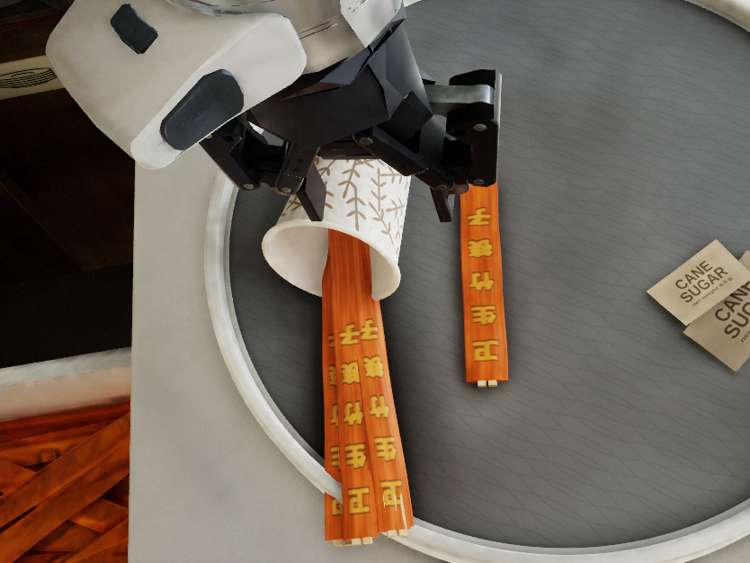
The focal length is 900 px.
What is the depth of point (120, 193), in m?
1.369
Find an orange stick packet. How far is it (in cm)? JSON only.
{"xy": [83, 455], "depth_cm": 72.5}
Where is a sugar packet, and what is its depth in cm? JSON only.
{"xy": [678, 293], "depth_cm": 56.2}
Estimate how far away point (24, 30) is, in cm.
102.6
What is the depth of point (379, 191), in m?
0.557
